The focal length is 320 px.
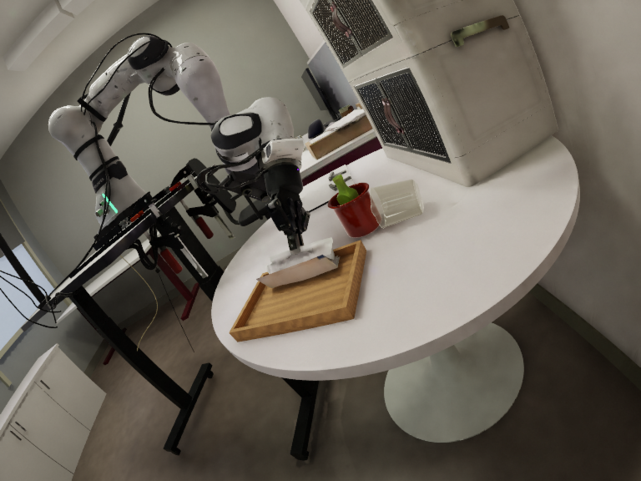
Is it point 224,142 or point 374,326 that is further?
point 224,142

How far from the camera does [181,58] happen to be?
66.0cm

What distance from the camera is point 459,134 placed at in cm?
52.1

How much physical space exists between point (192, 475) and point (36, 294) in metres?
1.066

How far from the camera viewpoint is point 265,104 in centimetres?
64.0

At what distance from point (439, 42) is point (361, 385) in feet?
3.976

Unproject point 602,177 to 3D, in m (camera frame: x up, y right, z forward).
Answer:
(0.139, 0.622, 0.501)

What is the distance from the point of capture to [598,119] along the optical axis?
1.425 feet

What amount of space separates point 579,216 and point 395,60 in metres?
0.613

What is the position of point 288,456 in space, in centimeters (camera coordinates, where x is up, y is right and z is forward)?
(-85.6, -12.7, 106.3)

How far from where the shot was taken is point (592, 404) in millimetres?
622

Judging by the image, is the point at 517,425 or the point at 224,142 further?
the point at 517,425

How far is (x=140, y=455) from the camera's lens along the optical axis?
1.381 meters

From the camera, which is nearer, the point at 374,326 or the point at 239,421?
the point at 374,326

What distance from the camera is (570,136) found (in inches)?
21.38

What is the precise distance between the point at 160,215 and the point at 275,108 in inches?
15.24

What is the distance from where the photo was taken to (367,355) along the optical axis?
36.7 cm
